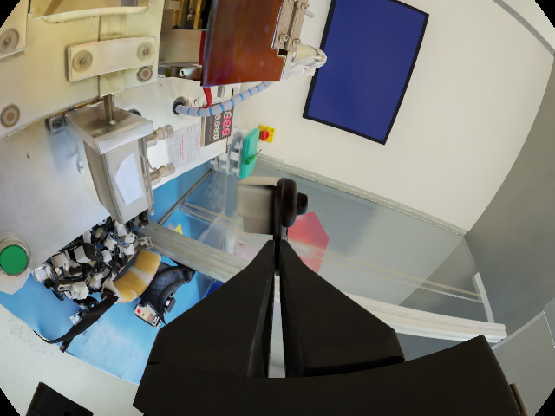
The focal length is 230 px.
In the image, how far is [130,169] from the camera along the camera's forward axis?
90mm

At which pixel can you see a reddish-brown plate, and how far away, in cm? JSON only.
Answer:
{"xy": [240, 34], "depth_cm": 10.5}

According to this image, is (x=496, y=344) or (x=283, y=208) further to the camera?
(x=496, y=344)

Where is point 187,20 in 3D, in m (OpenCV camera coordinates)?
(-0.054, -0.113, 0.097)

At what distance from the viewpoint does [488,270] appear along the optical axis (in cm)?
49.0

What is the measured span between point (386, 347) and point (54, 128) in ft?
0.581

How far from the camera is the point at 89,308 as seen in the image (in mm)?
241

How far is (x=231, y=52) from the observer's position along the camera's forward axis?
0.108m

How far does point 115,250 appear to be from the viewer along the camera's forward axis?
31.2 cm

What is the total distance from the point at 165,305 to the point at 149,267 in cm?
9.7

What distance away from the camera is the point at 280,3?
0.113m

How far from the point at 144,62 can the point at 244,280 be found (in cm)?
9.8

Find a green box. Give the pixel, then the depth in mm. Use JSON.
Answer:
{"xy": [251, 150], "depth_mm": 603}

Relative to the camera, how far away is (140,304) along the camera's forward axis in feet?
1.352

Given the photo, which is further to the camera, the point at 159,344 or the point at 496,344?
the point at 496,344

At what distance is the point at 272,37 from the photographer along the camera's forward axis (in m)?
0.130

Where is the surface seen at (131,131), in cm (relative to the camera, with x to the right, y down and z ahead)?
(-6.2, -3.3, 7.9)

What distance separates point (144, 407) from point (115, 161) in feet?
0.305

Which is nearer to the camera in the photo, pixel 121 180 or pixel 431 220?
pixel 121 180
